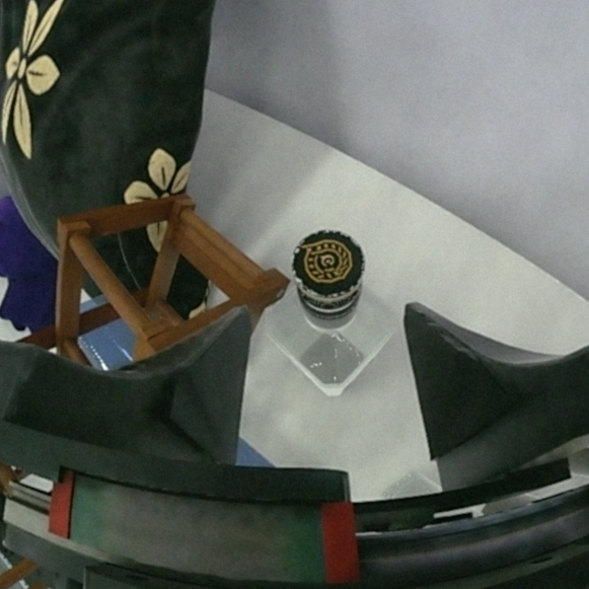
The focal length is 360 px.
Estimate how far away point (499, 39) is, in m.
0.262
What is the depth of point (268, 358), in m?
0.393
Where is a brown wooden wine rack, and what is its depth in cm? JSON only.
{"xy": [242, 290], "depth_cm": 27.3}
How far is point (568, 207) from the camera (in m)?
0.365
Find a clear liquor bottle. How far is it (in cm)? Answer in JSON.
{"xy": [305, 337], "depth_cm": 19.7}
